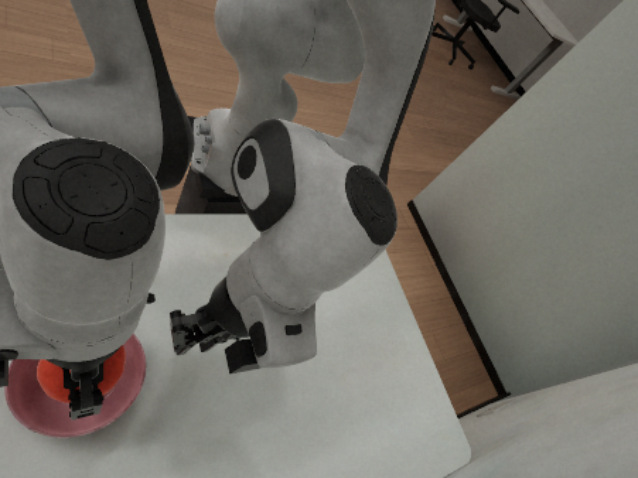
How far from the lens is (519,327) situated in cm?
182.0

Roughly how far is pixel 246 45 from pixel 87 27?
30.6 cm

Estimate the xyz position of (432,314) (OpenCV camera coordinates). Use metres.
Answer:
(0.584, 0.389, 1.999)

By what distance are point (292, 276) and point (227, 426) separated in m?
0.389

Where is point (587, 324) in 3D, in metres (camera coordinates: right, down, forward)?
(1.106, 0.352, 1.572)

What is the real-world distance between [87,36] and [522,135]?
187.5 cm

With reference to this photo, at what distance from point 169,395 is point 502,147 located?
1.809 meters

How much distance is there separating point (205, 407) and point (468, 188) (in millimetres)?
1788

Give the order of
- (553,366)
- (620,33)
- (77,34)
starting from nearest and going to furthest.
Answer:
(620,33) → (553,366) → (77,34)

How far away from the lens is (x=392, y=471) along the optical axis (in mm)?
696

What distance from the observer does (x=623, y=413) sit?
0.682 m

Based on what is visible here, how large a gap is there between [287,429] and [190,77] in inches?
77.22

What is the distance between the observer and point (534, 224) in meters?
1.747

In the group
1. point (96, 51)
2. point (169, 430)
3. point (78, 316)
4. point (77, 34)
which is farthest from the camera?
point (77, 34)

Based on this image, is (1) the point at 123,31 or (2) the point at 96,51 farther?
(2) the point at 96,51

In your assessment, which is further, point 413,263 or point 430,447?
point 413,263

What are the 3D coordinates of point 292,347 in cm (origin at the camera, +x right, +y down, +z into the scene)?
(-2.6, 10.6, 38.6)

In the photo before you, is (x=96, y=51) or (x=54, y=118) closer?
(x=54, y=118)

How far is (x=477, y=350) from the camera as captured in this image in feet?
6.584

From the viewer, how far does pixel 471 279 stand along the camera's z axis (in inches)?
80.12

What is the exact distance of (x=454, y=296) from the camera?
2.116 meters

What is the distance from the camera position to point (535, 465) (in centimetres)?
57.4

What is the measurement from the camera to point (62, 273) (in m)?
0.214
